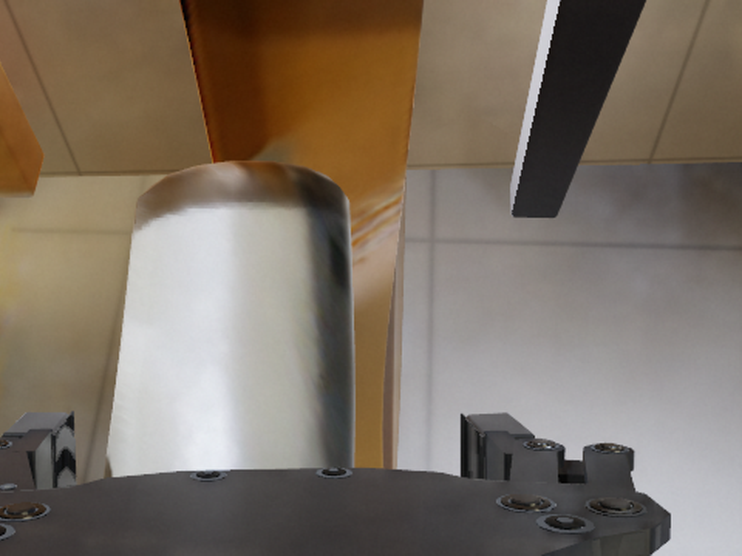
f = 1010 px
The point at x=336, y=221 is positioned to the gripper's right.
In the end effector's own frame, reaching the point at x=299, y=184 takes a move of 0.7 cm to the right, 5.0 cm up and 2.7 cm forward.
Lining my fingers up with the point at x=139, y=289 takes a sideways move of 2.6 cm to the left.
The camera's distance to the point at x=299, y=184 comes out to 21.1 cm.
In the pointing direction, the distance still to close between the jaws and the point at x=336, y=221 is 2.5 cm.
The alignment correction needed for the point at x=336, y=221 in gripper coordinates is 1.5 cm to the right and 4.2 cm up.
